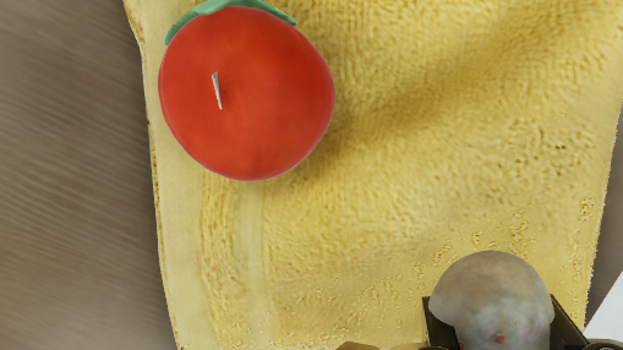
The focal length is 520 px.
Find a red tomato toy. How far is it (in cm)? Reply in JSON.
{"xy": [228, 75], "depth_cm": 13.8}
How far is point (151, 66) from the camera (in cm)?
18.2
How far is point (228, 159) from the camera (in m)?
0.150
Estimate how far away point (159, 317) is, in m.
0.237
